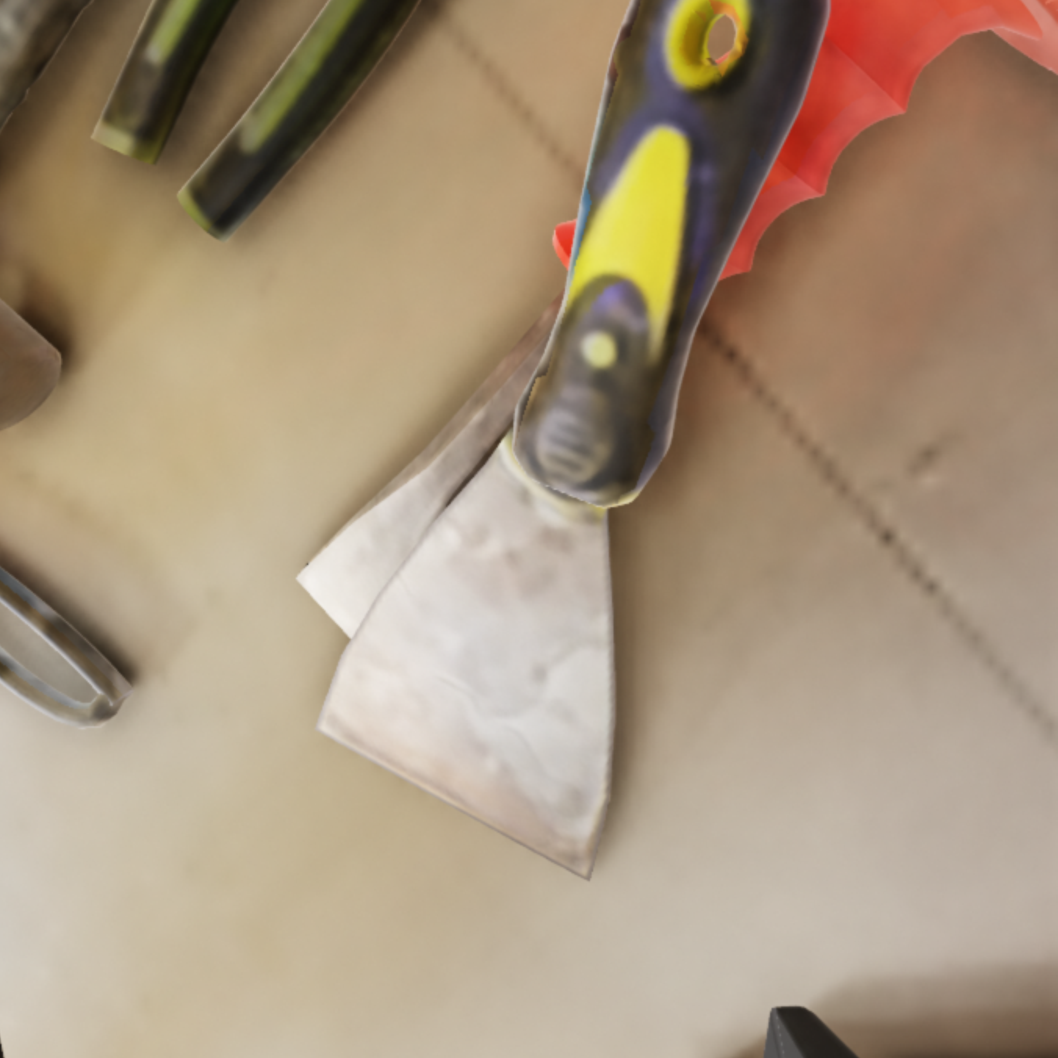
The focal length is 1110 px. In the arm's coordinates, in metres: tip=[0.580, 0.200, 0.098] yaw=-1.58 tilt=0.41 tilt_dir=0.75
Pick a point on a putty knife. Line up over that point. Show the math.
Putty knife: at (448, 681)
Spot straight below the gripper: (634, 642)
Gap right in the image ≈ -0.042 m
Gap up in the image ≈ -0.009 m
Image right, in the arm's axes = (cos(yaw), sin(yaw)) = (cos(-1.58), sin(-1.58)) = (-0.009, -1.000)
Image up, in the arm's axes = (-sin(yaw), cos(yaw)) = (1.000, -0.009)
Move = gap right × image right + gap up × image up = -0.042 × (-0.009, -1.000) + (-0.009) × (1.000, -0.009) = (-0.009, 0.042) m
Goal = tip + move = (0.580, 0.200) + (-0.009, 0.042) = (0.571, 0.242) m
Distance to move = √((-0.009)² + 0.042²) = 0.043 m
Lined up before moving (within 0.02 m)? 0.043 ≥ 0.02, so no
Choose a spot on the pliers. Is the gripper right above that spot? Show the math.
Pliers: at (379, 11)
Spot straight below the gripper: (634, 642)
Gap right in the image ≈ -0.055 m
Gap up in the image ≈ 0.139 m
Image right, in the arm's axes = (cos(yaw), sin(yaw)) = (cos(-1.58), sin(-1.58)) = (-0.009, -1.000)
Image up, in the arm's axes = (-sin(yaw), cos(yaw)) = (1.000, -0.009)
Move = gap right × image right + gap up × image up = -0.055 × (-0.009, -1.000) + 0.139 × (1.000, -0.009) = (0.139, 0.054) m
Goal = tip + move = (0.580, 0.200) + (0.139, 0.054) = (0.719, 0.254) m
Distance to move = √(0.139² + 0.054²) = 0.149 m
Lined up (within 0.02 m)? 0.149 ≥ 0.02, so no
